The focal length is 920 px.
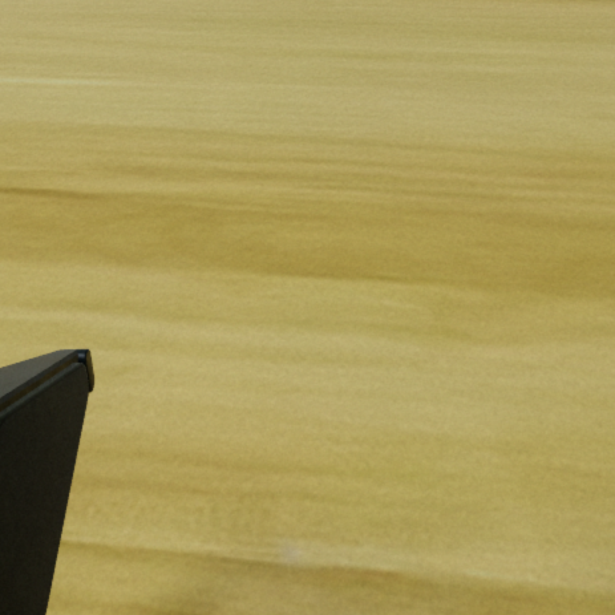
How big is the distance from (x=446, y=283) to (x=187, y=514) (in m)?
0.089

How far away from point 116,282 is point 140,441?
0.176ft

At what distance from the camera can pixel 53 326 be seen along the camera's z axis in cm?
23.5

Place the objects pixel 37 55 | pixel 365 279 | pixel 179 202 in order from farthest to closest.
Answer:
pixel 37 55 > pixel 179 202 > pixel 365 279

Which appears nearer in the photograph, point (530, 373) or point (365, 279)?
point (530, 373)

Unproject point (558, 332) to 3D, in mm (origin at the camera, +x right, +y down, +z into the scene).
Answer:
(61, 6, 223)

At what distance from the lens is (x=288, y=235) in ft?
0.832

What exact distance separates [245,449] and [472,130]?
0.132 m

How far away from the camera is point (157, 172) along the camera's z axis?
0.278m

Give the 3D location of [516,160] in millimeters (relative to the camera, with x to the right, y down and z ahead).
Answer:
(62, -44, 271)

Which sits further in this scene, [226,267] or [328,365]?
[226,267]

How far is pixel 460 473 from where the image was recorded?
0.197 m

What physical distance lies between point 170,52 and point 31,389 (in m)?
0.251

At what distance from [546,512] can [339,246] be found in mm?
93

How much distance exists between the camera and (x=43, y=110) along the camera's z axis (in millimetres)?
305

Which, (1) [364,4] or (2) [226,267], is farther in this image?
(1) [364,4]

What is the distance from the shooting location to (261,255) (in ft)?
0.816

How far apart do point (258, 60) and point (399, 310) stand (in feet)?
0.424

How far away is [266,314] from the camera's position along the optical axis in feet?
0.766

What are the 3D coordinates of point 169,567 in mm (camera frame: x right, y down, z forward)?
(-28, 52, 186)

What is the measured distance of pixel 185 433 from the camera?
20.9 cm

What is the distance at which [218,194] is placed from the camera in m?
0.268

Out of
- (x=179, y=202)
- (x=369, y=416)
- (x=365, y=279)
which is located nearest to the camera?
(x=369, y=416)
